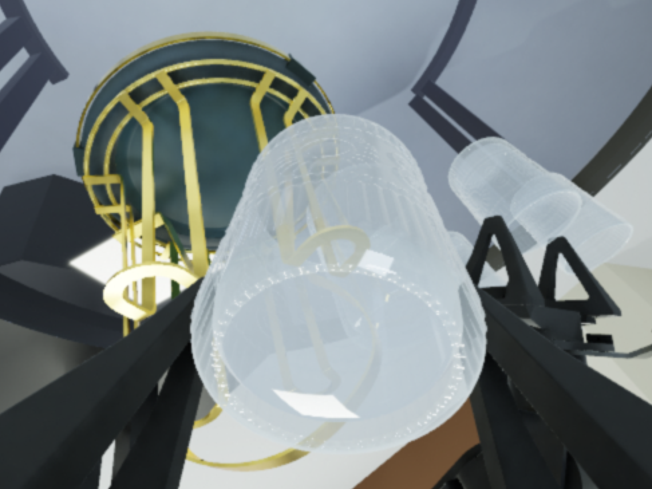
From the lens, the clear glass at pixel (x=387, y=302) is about 8.3 cm away.
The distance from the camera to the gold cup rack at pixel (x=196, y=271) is 16.0 cm.
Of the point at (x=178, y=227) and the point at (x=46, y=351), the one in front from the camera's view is the point at (x=178, y=227).
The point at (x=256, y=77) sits 24.0 cm from the camera.
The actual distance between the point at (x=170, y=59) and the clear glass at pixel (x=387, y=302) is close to 21.8 cm.
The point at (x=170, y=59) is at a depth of 21.8 cm.
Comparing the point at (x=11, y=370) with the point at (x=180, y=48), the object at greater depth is the point at (x=11, y=370).
